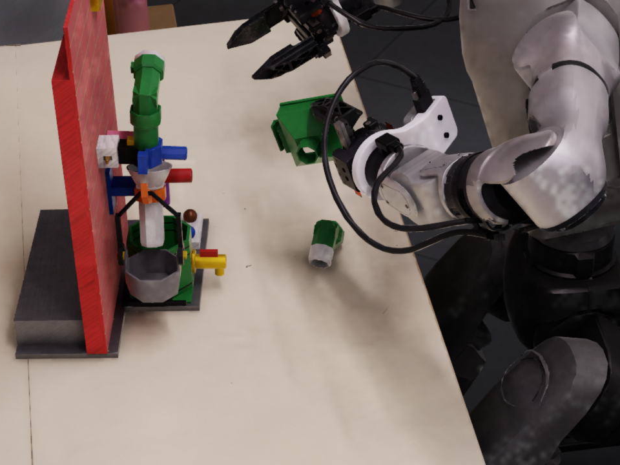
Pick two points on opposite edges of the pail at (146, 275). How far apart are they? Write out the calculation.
True size ≈ 5.3 cm
Endpoints: (125, 276), (180, 275)
Apparent size = √((180 − 125)² + (276 − 275)²) = 55 px
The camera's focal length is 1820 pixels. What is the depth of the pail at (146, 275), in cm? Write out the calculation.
Distance = focal length × true size / apparent size = 1820 × 5.3 / 55 = 175.4 cm
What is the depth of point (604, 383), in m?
1.812
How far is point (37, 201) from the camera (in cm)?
199.0
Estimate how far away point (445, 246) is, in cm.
319.6
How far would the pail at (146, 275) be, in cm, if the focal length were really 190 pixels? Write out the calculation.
Distance = focal length × true size / apparent size = 190 × 5.3 / 55 = 18.3 cm
